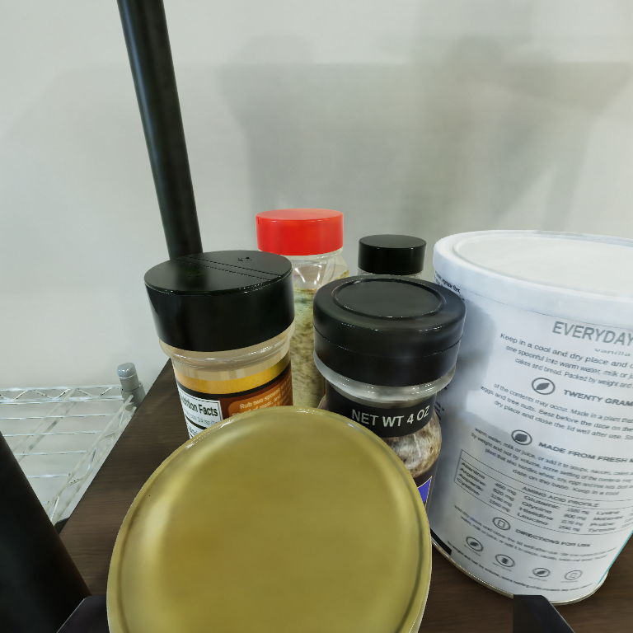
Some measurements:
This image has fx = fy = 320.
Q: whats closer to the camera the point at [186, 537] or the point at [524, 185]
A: point at [186, 537]
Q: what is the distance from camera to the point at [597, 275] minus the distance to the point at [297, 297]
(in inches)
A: -3.4
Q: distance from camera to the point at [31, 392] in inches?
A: 20.0
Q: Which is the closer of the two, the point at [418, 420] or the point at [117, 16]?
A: point at [418, 420]
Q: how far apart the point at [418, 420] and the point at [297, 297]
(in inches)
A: 4.1
